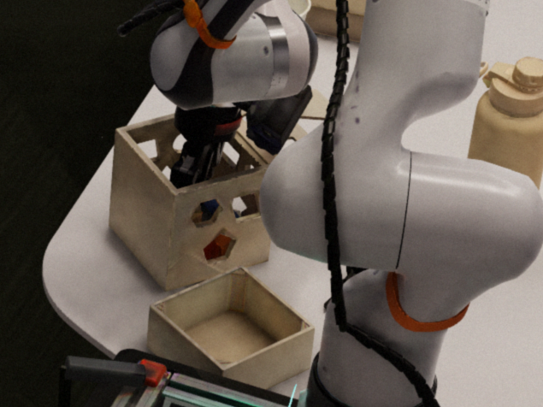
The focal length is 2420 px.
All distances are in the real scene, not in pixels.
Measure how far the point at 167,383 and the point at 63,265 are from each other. 0.38 m.
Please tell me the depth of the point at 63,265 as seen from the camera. 2.82 m.
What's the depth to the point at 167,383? 2.48 m.
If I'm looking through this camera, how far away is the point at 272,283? 2.83 m.
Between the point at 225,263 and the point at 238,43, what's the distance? 0.36 m.
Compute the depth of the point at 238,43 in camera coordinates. 2.56 m.
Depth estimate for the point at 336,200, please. 2.11 m.
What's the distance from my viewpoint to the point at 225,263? 2.82 m.
